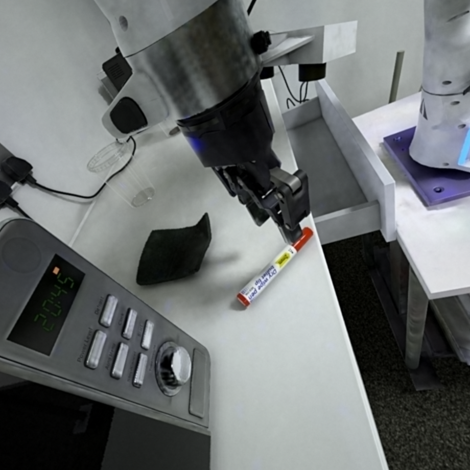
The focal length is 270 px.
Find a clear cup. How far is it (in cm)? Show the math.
Pixel: (112, 169)
Edges: (101, 149), (143, 204)
Size in pixels = sqrt((143 - 101)**2 + (204 - 149)**2) = 69 px
True size ~ 15.7 cm
Depth = focal length * true size / size in pixels = 270 * 15.7 / 69 = 61.4 cm
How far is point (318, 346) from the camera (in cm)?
28.1
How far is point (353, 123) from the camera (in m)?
0.598
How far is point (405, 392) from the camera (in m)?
0.924
